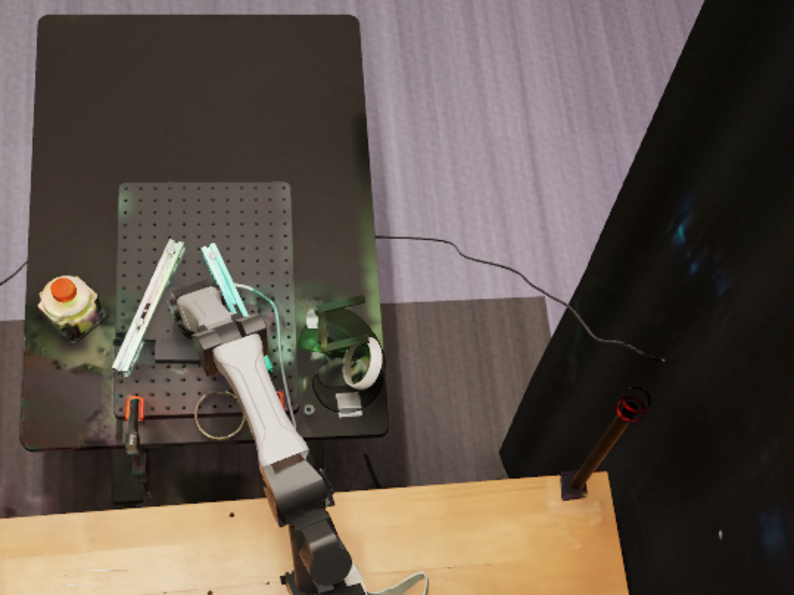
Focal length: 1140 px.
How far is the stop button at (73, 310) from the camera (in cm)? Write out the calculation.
Physical span ≈ 10.4 cm
Edges: (47, 284), (92, 329)
Span in pixels = √((92 − 47)² + (329 − 284)²) = 64 px
Distance from the camera = focal length × physical span / span in pixels = 1140 × 10.4 / 64 = 185.2 cm
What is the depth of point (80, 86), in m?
2.12
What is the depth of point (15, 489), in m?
2.67
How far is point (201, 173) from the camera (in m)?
2.09
